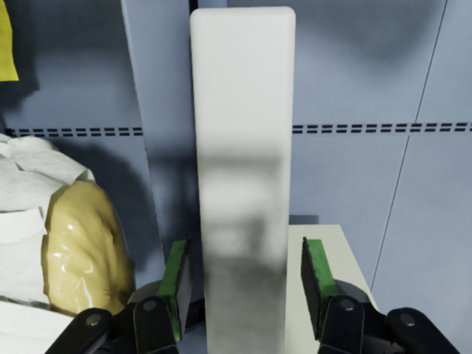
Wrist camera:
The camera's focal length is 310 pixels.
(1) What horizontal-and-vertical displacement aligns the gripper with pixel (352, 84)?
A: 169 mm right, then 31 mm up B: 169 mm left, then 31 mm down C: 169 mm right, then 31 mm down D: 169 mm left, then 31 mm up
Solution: A
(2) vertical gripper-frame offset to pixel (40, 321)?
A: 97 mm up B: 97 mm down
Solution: B
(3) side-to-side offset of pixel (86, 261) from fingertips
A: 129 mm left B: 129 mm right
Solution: A
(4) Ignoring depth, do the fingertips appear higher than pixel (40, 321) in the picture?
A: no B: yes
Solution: B
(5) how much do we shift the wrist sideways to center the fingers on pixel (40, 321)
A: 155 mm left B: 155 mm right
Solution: A
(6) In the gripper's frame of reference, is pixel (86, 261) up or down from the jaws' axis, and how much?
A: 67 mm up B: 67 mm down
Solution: B
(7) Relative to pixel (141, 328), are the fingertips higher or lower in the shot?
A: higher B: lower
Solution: A
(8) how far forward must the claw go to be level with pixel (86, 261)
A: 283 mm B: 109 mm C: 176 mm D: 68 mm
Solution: D
